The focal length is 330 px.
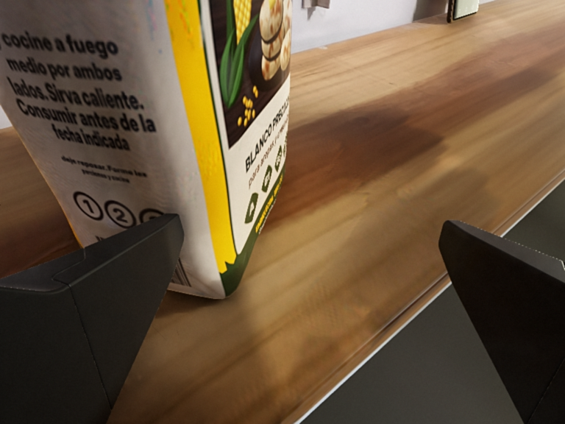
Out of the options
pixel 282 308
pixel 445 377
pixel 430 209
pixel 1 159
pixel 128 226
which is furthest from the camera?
pixel 445 377

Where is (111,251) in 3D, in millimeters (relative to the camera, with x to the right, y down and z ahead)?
(-40, 9, 77)

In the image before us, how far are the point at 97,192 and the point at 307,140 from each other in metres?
0.16

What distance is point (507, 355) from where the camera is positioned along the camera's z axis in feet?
0.27

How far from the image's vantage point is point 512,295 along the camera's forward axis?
7.9 centimetres

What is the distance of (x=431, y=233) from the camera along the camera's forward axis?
0.17 metres

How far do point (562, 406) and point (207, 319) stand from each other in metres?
0.11

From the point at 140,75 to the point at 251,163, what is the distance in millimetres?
54

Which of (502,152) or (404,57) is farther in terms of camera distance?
(404,57)

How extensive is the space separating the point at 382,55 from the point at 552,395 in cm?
37.9

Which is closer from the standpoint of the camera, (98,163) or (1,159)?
(98,163)

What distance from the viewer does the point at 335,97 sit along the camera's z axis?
296mm

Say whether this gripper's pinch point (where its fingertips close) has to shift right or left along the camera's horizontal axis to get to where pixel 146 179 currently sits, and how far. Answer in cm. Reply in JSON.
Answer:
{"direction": "left", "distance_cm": 5.1}

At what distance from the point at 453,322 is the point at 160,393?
1523 mm

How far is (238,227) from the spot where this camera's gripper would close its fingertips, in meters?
0.03

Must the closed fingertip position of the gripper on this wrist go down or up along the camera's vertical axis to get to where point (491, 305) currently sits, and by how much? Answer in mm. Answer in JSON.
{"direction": "down", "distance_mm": 18}

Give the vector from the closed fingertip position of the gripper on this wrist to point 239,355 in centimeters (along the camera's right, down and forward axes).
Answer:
(-2.6, 4.9, 1.5)

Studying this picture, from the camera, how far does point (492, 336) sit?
8.6 cm

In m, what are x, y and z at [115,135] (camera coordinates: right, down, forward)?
(-0.046, -0.021, 0.091)

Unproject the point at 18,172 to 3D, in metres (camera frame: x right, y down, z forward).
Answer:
(-0.171, -0.025, 0.213)

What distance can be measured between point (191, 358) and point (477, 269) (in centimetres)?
10.4

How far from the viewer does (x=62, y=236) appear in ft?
0.57

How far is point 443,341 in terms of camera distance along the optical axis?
1317 millimetres

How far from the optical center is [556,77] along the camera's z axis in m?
0.33

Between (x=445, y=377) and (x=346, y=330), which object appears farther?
(x=445, y=377)

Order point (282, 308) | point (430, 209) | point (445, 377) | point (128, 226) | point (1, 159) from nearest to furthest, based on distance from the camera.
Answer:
point (128, 226), point (282, 308), point (430, 209), point (1, 159), point (445, 377)

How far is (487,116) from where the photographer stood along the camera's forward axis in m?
0.27
